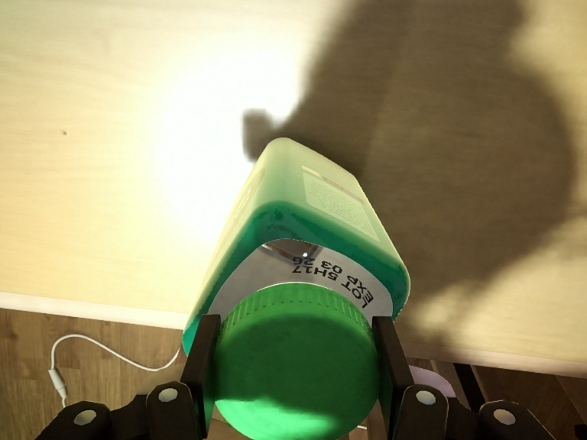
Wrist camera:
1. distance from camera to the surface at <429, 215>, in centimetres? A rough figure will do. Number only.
33
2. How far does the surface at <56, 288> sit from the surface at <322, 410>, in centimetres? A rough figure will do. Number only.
30
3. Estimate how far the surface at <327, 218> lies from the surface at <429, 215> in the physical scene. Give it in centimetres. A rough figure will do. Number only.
19
